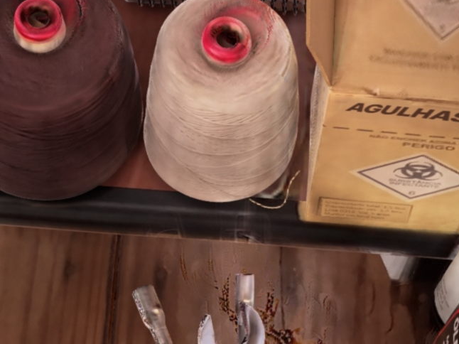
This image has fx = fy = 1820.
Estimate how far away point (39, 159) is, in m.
1.277
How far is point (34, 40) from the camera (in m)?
1.212
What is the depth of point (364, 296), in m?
1.403
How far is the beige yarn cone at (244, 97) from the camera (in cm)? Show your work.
Actual span ≈ 10.6 cm
Edge pixels: (147, 89), (299, 103)
Span in the image = √((299 − 147)² + (103 − 89)²) = 153 px
Distance = focal length × actual span / span in the image = 1820 × 10.6 / 153 = 126.1 cm
